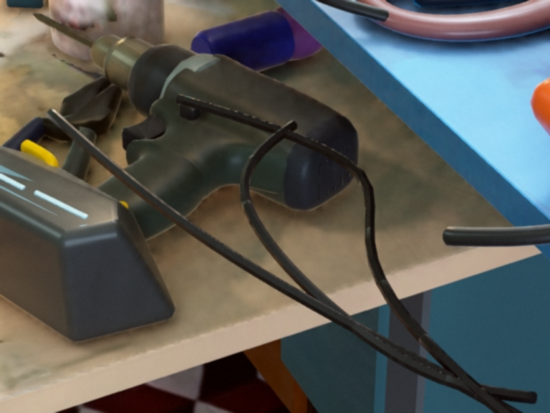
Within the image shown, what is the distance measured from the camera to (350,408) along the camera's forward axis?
53.23 inches

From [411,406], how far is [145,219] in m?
0.273

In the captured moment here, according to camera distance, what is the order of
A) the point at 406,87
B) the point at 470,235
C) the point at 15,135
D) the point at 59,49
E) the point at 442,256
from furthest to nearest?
the point at 59,49
the point at 15,135
the point at 442,256
the point at 406,87
the point at 470,235

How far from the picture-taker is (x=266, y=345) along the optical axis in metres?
1.567

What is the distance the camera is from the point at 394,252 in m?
0.929

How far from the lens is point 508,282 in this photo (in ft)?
4.249

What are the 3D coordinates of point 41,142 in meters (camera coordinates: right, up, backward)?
(-0.135, 0.037, -1.015)

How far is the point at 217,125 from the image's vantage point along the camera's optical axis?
37.39 inches

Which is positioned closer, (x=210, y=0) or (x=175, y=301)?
(x=175, y=301)

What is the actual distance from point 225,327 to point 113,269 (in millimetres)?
70

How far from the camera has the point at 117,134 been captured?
102.2 centimetres

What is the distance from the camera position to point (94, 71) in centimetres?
108.0

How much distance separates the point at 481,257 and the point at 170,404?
80.8 centimetres

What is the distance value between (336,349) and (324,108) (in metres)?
0.431

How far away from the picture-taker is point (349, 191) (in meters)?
0.975

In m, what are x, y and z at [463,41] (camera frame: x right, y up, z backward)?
(0.077, 0.067, -0.714)

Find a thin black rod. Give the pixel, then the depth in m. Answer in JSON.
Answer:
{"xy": [513, 236], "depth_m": 0.586}

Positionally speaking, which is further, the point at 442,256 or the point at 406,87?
the point at 442,256
